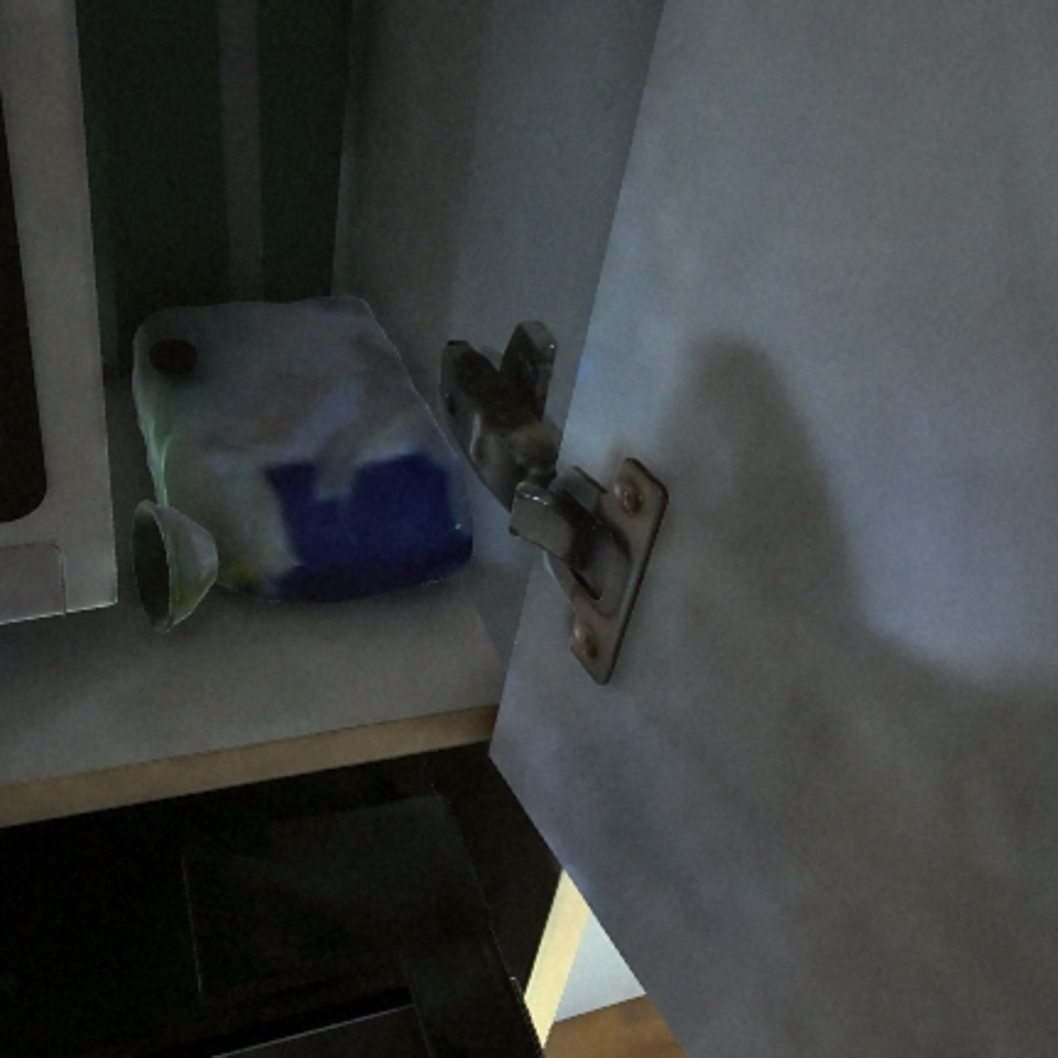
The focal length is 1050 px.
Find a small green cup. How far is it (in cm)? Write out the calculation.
Position in the image: (180, 586)
Edges: (175, 509), (175, 624)
Apparent size = 624 - 509 = 115 px
Physical size ≈ 3.5 cm
Depth = focal length * physical size / apparent size = 1050 * 3.5 / 115 = 32.0 cm
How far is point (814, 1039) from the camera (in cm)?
22.3
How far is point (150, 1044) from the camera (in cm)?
30.7
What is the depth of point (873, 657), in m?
0.19
